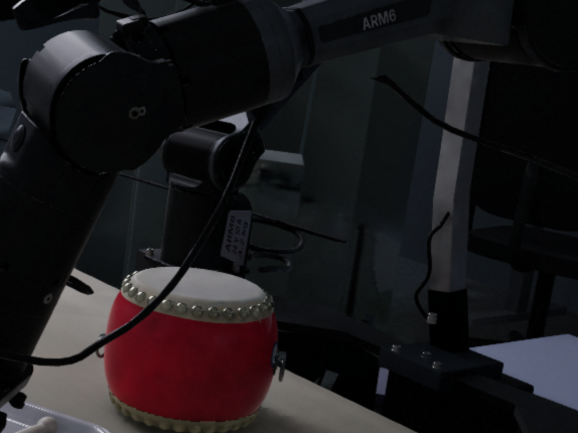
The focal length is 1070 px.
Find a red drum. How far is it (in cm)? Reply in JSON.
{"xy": [218, 327], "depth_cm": 80.1}
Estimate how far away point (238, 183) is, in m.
1.152
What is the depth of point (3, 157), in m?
0.527
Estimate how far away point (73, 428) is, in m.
0.787
